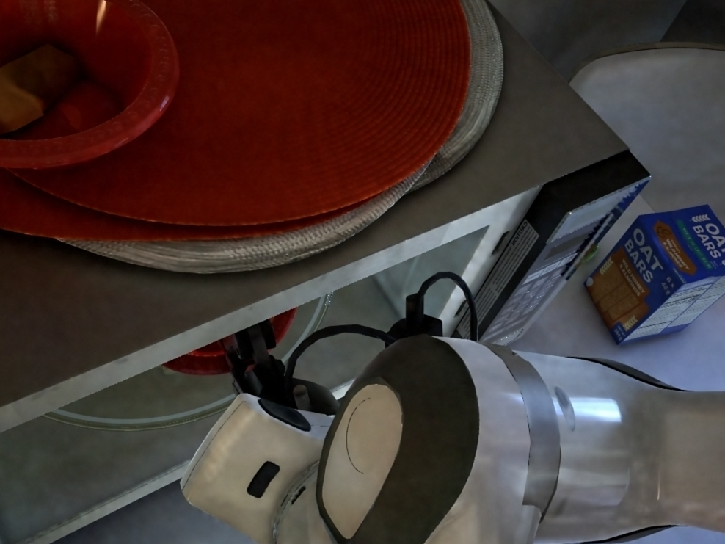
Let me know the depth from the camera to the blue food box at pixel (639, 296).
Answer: 28.7 inches
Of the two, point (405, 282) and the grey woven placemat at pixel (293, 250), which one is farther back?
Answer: point (405, 282)
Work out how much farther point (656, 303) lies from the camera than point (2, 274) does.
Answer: 13.3 inches
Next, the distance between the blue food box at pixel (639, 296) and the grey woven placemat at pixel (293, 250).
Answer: 18.8 inches
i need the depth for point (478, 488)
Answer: 10.5 inches
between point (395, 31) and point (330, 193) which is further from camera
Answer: point (395, 31)
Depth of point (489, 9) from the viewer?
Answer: 22.8 inches
